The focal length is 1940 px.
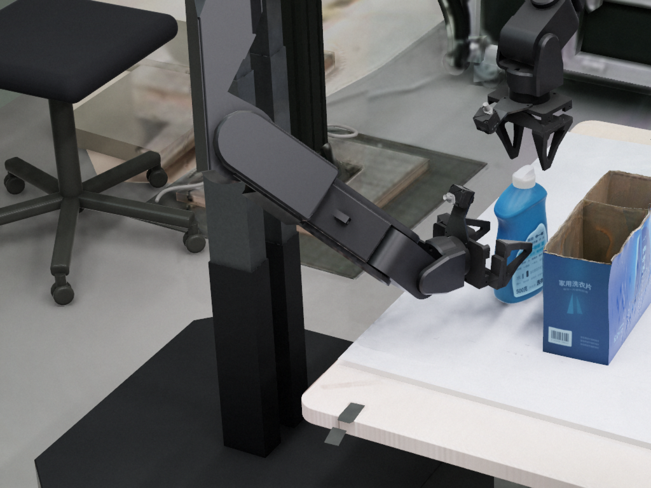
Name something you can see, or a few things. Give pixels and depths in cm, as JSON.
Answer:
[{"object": "blue open cardboard box", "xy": [606, 281], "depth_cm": 256.2}]

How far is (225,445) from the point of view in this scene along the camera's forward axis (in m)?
3.21

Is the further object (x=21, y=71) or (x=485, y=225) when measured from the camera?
(x=21, y=71)

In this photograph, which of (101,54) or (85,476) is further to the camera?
(101,54)

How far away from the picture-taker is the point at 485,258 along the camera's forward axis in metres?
2.64

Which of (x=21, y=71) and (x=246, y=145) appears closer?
(x=246, y=145)

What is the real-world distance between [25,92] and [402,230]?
5.260ft

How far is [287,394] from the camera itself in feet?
10.55

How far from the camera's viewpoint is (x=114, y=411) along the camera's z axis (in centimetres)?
331.0

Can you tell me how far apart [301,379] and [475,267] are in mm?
649

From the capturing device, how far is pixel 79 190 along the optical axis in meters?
4.31

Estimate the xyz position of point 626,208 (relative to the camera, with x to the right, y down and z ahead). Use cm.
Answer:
(41.4, -4.9, 267.1)

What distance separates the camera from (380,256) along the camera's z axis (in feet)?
8.43

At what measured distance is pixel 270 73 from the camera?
2928 mm

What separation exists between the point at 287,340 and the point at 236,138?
75.0 cm

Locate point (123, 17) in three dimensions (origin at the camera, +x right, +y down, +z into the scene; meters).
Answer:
(-0.436, -0.488, 4.184)

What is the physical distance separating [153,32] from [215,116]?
1687mm

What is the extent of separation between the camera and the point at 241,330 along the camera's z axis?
3.07 meters
